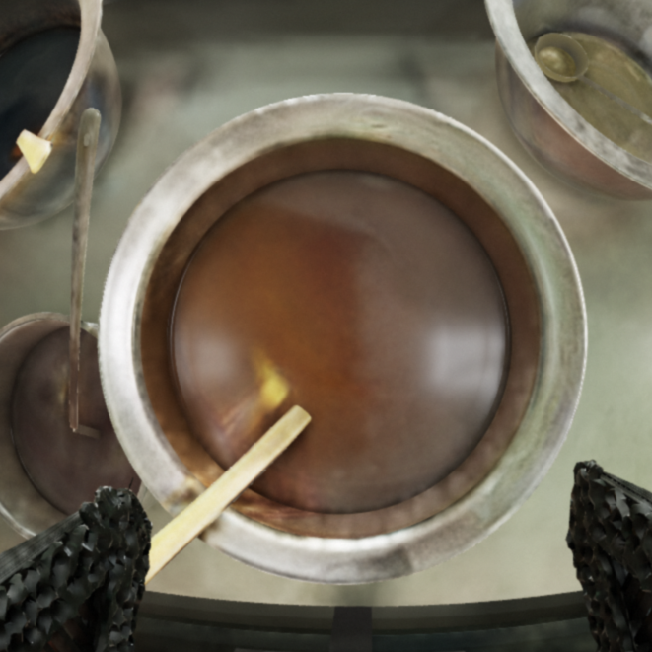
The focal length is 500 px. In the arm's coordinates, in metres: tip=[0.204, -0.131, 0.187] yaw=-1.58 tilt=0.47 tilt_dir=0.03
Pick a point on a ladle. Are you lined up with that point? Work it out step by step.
Ladle: pixel (81, 207)
Spot straight below the gripper: (361, 408)
Offset right in the image ≈ -0.174 m
Offset up in the image ≈ 0.136 m
Image right, in the arm's axes = (cos(yaw), sin(yaw)) = (cos(-1.58), sin(-1.58)) = (-0.009, -1.000)
Image up, in the arm's axes = (-sin(yaw), cos(yaw)) = (1.000, -0.009)
Move = offset right * image right + offset up * image up = -0.174 * (-0.009, -1.000) + 0.136 * (1.000, -0.009) = (0.138, 0.173) m
Target = tip + move = (0.204, -0.131) + (0.138, 0.173) = (0.342, 0.042) m
Length of the move = sqrt(0.138^2 + 0.173^2) = 0.221 m
Lined up (within 0.02 m)? 0.221 >= 0.02, so no
